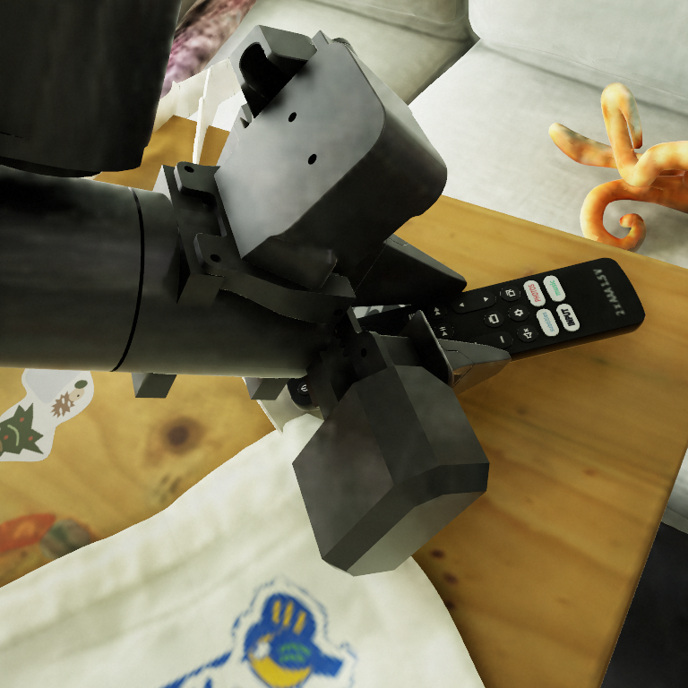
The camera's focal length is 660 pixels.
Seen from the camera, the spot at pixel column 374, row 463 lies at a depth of 7 in.
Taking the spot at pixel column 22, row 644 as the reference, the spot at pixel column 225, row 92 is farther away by 8 in.
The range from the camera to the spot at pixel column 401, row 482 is 7 in.
